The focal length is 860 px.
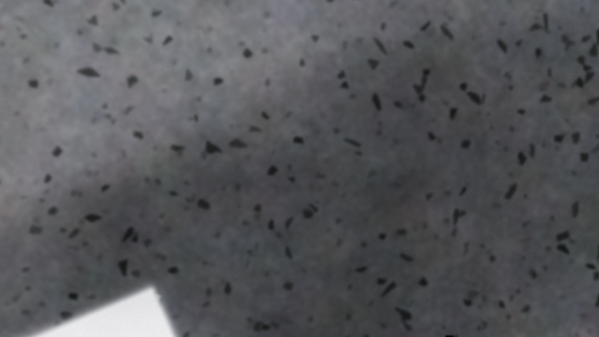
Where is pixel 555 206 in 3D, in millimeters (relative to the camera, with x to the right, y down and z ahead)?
(45, 7, 152)

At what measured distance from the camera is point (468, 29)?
0.148 meters

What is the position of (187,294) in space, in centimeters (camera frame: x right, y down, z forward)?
(-1.9, 2.1, 14.6)

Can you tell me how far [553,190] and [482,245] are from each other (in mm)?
16

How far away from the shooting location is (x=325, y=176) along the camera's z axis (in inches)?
5.79

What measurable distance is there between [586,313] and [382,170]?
0.151ft

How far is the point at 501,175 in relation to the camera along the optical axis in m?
0.151

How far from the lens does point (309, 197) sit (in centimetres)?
14.7

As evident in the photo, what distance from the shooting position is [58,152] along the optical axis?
141mm

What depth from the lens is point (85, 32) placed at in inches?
5.52

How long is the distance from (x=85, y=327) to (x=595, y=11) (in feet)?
0.337

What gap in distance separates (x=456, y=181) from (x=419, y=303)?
0.88 inches

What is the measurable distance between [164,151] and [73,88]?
0.058 ft

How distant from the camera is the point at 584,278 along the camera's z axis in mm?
154

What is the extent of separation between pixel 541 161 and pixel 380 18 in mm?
38

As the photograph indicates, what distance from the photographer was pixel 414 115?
0.148 m

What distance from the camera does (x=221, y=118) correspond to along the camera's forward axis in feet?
0.473

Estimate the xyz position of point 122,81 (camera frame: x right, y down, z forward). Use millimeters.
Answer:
(-29, -14, 142)
